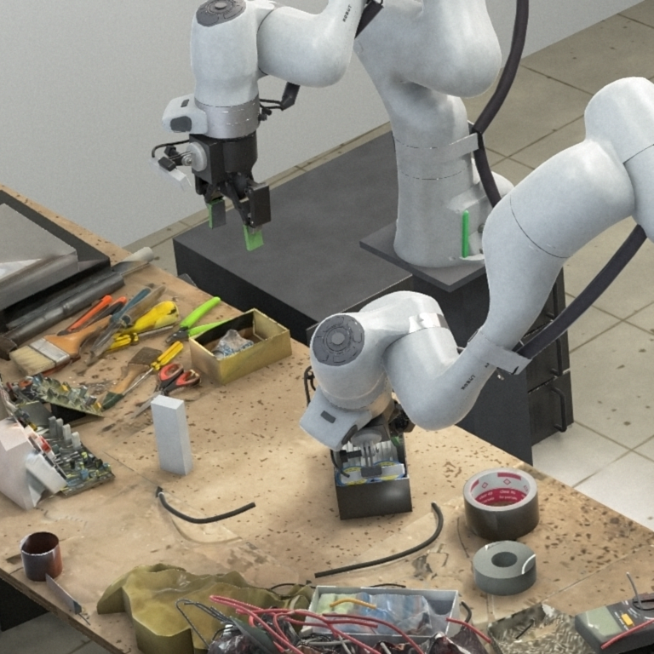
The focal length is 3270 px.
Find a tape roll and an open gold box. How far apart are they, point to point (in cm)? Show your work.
Tape roll: pixel (521, 486), depth: about 431.6 cm
Open gold box: pixel (261, 332), depth: about 475.4 cm
Gap in the image plane: about 39.4 cm
Depth gap = 475.4 - 431.6 = 43.8 cm
Straight-line distance = sqrt(gap in the image plane^2 + depth gap^2) = sqrt(39.4^2 + 43.8^2) = 58.9 cm
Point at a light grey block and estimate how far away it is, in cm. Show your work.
Pixel: (170, 421)
Opposite edges: (155, 437), (188, 433)
Span in the image = sqrt((188 - 155)^2 + (437 - 433)^2) = 33 px
Physical span: about 4.6 cm
Distance from the camera = focal length * physical span / span in the image = 3270 * 4.6 / 33 = 455.8 cm
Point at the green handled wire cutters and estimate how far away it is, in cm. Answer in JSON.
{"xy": [203, 308], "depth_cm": 482.7}
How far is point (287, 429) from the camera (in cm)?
454.8
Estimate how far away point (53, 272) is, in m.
4.86
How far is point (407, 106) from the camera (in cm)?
475.2
